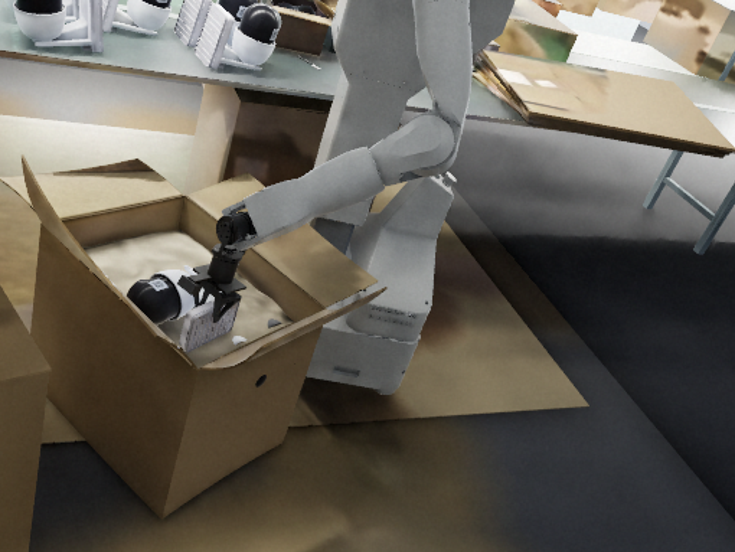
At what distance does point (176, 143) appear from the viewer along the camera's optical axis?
3353 millimetres

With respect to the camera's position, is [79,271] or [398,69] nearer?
[79,271]

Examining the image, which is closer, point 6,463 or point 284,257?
point 6,463

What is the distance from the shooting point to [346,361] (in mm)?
2265

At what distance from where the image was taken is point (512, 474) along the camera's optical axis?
230.3 centimetres

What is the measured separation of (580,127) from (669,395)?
42.16 inches

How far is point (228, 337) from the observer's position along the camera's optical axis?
6.050 ft

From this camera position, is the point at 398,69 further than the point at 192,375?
Yes

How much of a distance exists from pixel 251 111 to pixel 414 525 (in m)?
1.290

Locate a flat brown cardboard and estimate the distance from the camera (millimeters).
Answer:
[569,108], 2558 millimeters

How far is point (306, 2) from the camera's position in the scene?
2504 millimetres

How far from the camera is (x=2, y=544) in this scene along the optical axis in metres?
1.453

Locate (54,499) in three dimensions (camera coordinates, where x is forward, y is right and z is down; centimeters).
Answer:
(178.6, -70.2, 50.0)

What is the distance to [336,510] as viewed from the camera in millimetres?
2001

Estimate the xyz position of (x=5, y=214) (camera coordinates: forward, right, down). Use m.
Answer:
(2.593, -1.178, -0.201)

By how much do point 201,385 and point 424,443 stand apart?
882mm

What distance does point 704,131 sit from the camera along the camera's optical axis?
277.5 centimetres

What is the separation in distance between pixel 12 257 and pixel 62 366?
67.2 centimetres
